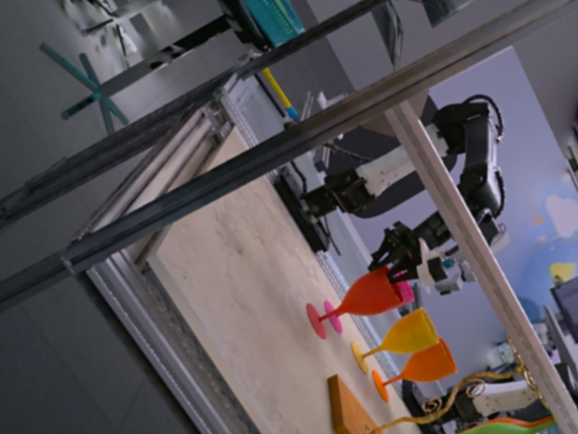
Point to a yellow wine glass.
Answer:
(413, 332)

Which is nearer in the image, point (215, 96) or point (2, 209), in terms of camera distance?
point (215, 96)

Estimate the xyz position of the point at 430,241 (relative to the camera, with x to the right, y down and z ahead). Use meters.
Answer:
(0.257, 0.045, 1.439)

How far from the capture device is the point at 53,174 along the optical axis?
2022 mm

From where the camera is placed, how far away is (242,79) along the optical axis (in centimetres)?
190.1

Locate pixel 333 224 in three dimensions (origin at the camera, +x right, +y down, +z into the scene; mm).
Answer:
(117, 21, 2086)

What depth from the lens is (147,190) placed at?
1202 mm

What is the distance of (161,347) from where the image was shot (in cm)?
99.8

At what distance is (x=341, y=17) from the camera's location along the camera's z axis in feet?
6.010

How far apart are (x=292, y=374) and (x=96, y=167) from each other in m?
0.798

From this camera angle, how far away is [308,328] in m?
1.447

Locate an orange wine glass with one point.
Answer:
(433,357)

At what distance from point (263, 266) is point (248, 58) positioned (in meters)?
0.882

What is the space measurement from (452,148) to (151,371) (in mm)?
894

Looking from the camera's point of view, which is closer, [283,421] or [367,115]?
[367,115]

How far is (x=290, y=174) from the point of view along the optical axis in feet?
5.687

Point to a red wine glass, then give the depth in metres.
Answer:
(362, 302), 1.451 metres

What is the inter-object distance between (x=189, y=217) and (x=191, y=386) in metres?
0.268

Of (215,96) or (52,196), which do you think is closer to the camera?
(215,96)

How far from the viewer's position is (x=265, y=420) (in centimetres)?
107.2
